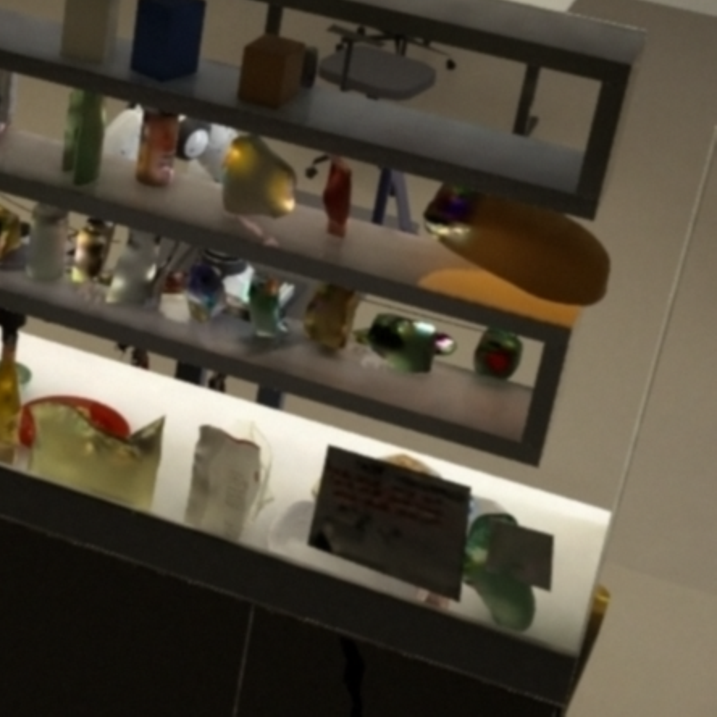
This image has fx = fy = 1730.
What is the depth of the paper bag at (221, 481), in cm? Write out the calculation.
True size ~ 13.4 cm
Endpoints: (192, 476), (259, 489)
Size in the image = sqrt((259 - 192)**2 + (489 - 476)**2) = 68 px
Distance from the camera = focal length * true size / size in the image = 1730 * 13.4 / 68 = 340.9 cm
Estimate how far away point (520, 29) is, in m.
2.83
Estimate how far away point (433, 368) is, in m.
3.23
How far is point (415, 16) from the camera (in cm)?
282.6
